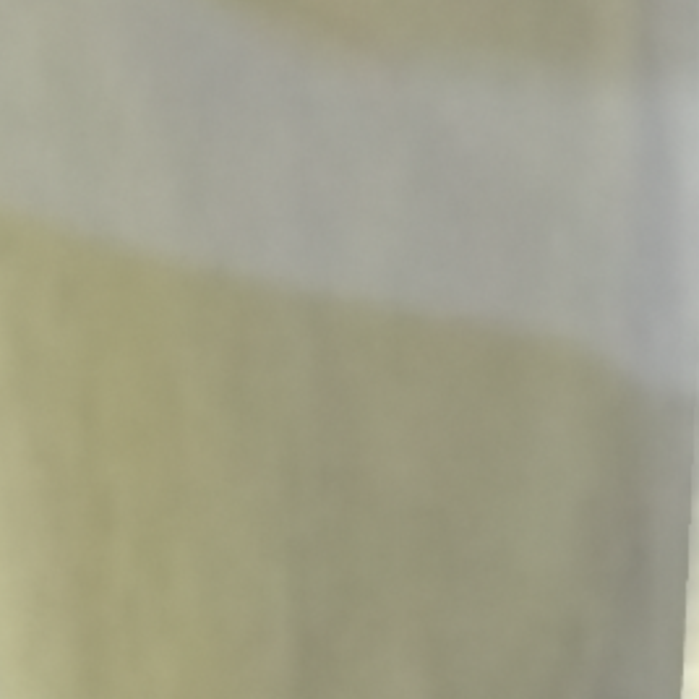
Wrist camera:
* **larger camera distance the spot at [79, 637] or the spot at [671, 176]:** spot at [79, 637]
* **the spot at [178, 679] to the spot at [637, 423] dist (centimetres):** 4.8
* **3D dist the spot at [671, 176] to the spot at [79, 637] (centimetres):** 7.1
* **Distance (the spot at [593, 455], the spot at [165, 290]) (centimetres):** 3.4
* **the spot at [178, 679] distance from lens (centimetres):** 14.2
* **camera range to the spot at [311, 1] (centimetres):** 11.4
